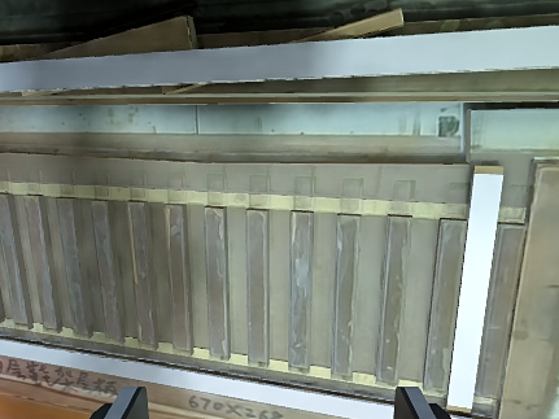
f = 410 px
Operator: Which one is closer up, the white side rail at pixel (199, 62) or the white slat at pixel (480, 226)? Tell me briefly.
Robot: The closer one is the white side rail.
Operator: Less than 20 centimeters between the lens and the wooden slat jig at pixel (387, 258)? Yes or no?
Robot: no
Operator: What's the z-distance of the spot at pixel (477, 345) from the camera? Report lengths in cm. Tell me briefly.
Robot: Roughly 37.8 centimeters from the viewpoint.
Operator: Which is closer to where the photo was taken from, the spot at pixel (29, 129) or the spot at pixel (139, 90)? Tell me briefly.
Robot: The spot at pixel (139, 90) is closer to the camera.
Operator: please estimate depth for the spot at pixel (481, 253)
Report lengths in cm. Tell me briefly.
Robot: Roughly 36.1 centimeters.
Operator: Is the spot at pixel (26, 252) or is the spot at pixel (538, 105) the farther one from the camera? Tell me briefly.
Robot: The spot at pixel (26, 252) sits farther back.
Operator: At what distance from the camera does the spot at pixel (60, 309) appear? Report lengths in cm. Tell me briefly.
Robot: Around 51.3 centimeters.
